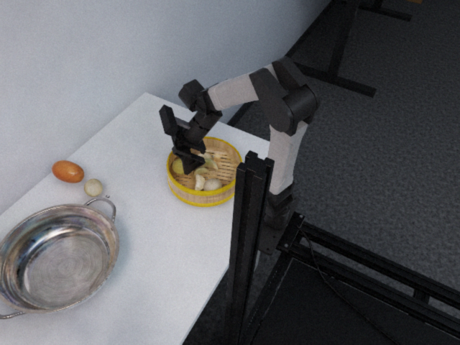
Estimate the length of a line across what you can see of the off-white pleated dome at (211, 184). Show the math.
Real size ~ 4.9 cm
Endpoints: (203, 185), (221, 183)
Size in pixels = sqrt((221 - 203)**2 + (185 - 183)**2) = 18 px
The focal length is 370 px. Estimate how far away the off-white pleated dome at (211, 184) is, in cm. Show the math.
Depth = focal length * real size / size in pixels = 370 * 4.9 / 18 = 100.7 cm
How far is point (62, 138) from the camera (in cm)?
110.9
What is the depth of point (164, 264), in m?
0.930
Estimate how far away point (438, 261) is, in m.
1.810
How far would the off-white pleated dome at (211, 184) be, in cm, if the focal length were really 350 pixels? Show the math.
Depth = focal length * real size / size in pixels = 350 * 4.9 / 18 = 95.3 cm
